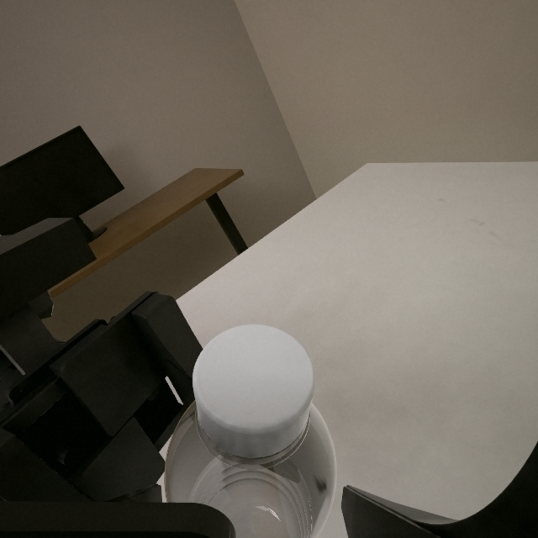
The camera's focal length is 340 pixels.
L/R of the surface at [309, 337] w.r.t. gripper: right
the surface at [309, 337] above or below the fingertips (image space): above
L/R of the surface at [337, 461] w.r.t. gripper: right
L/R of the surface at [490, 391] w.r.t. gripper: right
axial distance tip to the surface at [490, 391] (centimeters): 14.4
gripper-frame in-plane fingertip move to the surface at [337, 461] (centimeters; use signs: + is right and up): [7.3, -12.8]
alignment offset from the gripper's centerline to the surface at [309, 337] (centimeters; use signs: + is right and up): [6.8, -8.8]
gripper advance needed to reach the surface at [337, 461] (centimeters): 13.8
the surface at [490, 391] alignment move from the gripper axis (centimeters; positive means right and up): [20.7, -6.0]
